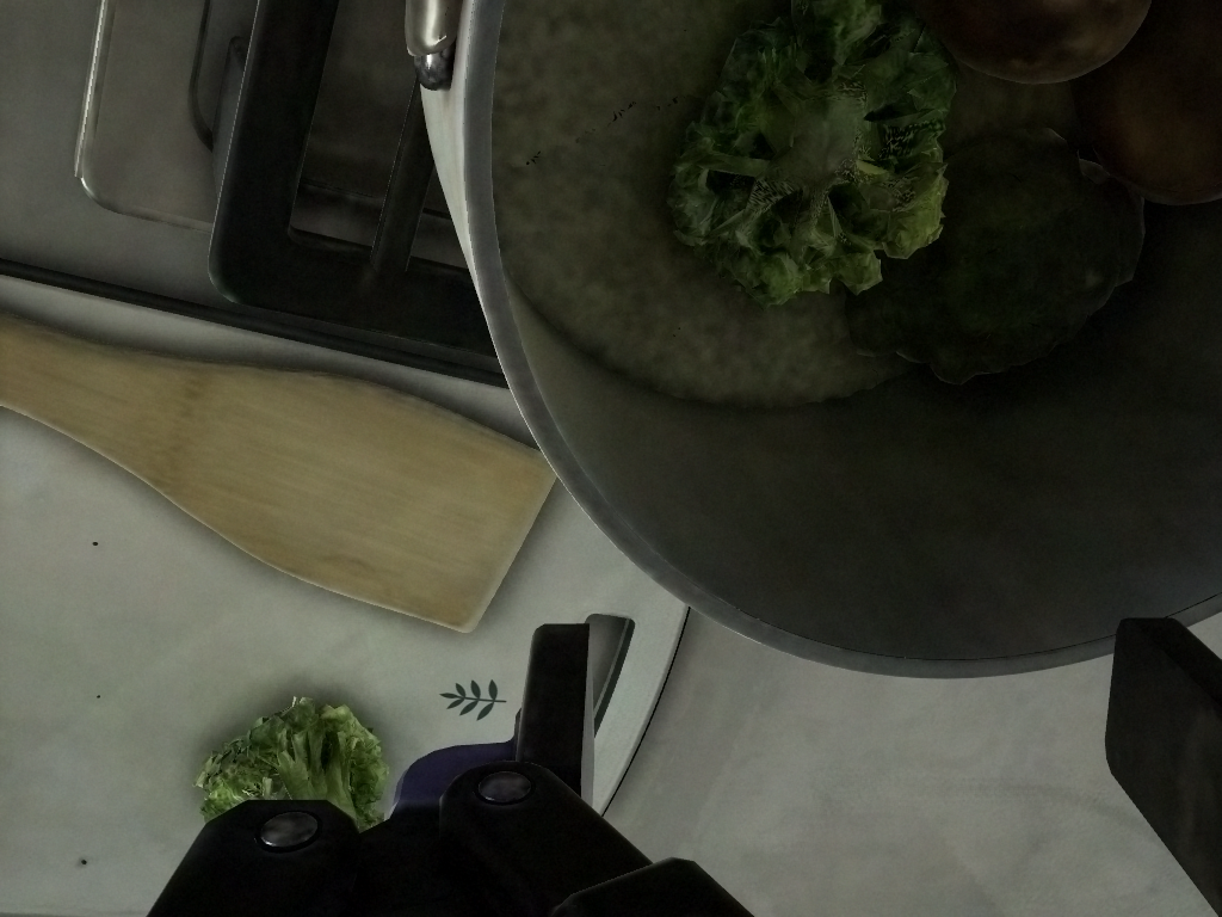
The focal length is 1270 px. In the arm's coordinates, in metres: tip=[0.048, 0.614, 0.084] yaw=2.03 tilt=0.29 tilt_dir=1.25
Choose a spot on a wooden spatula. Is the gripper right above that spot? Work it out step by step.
Wooden spatula: at (338, 443)
Where the gripper would land: (623, 309)
Gap right in the picture: about -0.065 m
Gap up in the picture: about -0.055 m
Picture right, in the arm's axes = (cos(yaw), sin(yaw)) = (cos(2.03), sin(2.03)) = (-0.443, 0.896)
Picture up, in the arm's axes = (-sin(yaw), cos(yaw)) = (-0.896, -0.443)
Move = gap right * picture right + gap up * picture up = -0.065 * (-0.443, 0.896) + (-0.055) * (-0.896, -0.443) = (0.078, -0.034) m
New position = tip + move = (0.048, 0.614) + (0.078, -0.034) = (0.126, 0.580) m
Distance to move = sqrt(0.078^2 + (-0.034)^2) = 0.085 m
Lined up (within 0.02 m)? 0.085 >= 0.02, so no
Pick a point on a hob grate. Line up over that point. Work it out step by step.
Hob grate: at (339, 281)
Where the gripper would land: (623, 309)
Gap right in the picture: about -0.060 m
Gap up in the picture: about 0.002 m
Picture right, in the arm's axes = (cos(yaw), sin(yaw)) = (cos(2.03), sin(2.03)) = (-0.443, 0.896)
Picture up, in the arm's axes = (-sin(yaw), cos(yaw)) = (-0.896, -0.443)
Move = gap right * picture right + gap up * picture up = -0.060 * (-0.443, 0.896) + 0.002 * (-0.896, -0.443) = (0.025, -0.055) m
New position = tip + move = (0.048, 0.614) + (0.025, -0.055) = (0.073, 0.559) m
Distance to move = sqrt(0.025^2 + (-0.055)^2) = 0.060 m
Already lined up (within 0.02 m)? 0.060 >= 0.02, so no
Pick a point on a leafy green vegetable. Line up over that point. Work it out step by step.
Leafy green vegetable: at (861, 111)
Where the gripper would land: (623, 309)
Gap right in the picture: about 0.042 m
Gap up in the picture: about 0.046 m
Picture right, in the arm's axes = (cos(yaw), sin(yaw)) = (cos(2.03), sin(2.03)) = (-0.443, 0.896)
Picture up, in the arm's axes = (-sin(yaw), cos(yaw)) = (-0.896, -0.443)
Move = gap right * picture right + gap up * picture up = 0.042 * (-0.443, 0.896) + 0.046 * (-0.896, -0.443) = (-0.060, 0.017) m
New position = tip + move = (0.048, 0.614) + (-0.060, 0.017) = (-0.012, 0.631) m
Distance to move = sqrt((-0.060)^2 + 0.017^2) = 0.062 m
Already lined up (within 0.02 m)? 0.062 >= 0.02, so no
